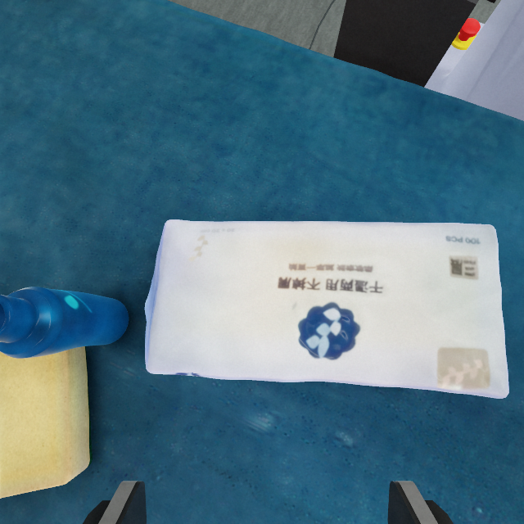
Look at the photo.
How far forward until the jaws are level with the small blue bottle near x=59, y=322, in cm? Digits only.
7.1
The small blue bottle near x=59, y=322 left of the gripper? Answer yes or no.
yes
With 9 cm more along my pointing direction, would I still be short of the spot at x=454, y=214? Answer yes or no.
yes
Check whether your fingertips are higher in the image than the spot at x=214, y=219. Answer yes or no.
no
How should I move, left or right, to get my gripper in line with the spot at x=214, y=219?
left
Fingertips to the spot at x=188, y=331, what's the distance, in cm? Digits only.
9.1
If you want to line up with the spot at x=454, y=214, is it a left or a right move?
right
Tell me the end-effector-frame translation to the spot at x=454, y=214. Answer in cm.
right 17.1 / up 10.5 / forward 18.4
